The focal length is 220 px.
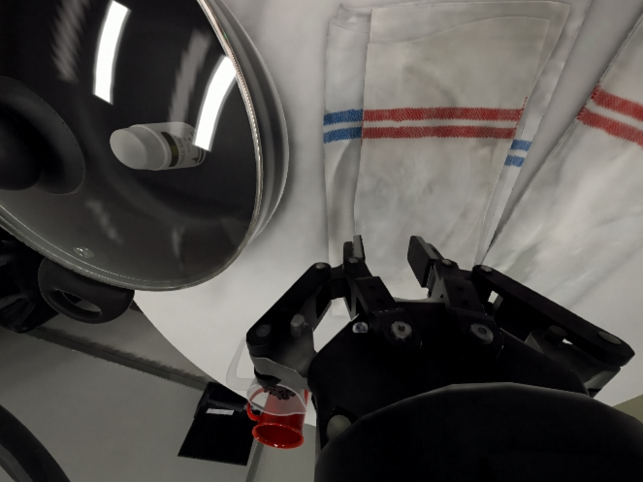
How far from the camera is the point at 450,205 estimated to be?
0.755 ft

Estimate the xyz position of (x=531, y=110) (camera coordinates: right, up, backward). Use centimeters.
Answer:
(19.2, 11.7, -18.7)

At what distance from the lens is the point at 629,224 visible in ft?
0.684

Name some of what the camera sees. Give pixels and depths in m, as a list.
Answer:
- white towel (355, 32): 0.188 m

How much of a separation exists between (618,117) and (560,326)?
0.801 ft

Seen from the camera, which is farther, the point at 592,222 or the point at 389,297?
the point at 592,222

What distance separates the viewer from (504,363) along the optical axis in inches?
2.50

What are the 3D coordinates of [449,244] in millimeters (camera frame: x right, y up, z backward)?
(157, -6, -250)

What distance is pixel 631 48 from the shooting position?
0.516 ft

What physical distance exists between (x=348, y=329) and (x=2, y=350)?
1165 millimetres

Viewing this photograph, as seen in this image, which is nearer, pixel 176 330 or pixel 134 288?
pixel 134 288

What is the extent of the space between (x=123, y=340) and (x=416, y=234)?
1081 mm

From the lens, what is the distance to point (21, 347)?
2.386 feet

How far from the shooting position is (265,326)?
8.1 centimetres

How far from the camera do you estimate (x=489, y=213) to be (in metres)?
0.230

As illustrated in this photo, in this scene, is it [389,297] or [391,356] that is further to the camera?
[389,297]

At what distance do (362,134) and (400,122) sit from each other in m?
0.037

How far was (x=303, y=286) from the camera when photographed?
0.339ft
